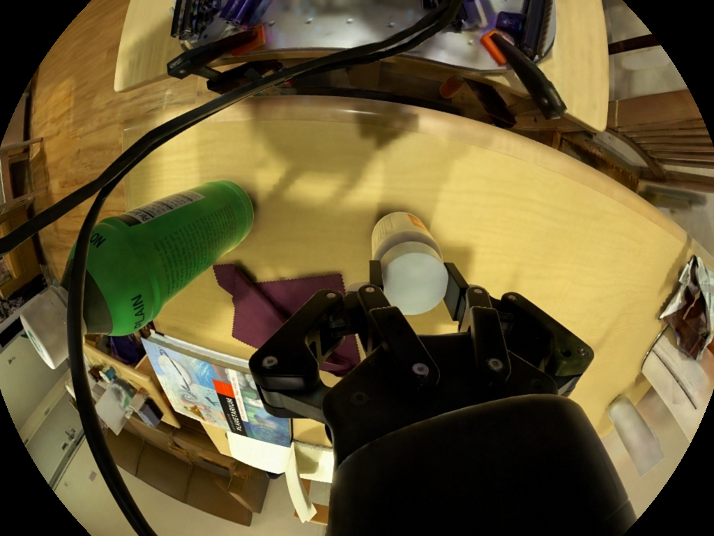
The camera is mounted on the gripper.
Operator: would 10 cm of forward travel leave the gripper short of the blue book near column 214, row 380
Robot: no
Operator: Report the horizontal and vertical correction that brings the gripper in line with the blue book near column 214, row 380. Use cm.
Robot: left by 23.9; down by 19.7
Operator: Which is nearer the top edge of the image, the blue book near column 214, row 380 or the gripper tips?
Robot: the gripper tips
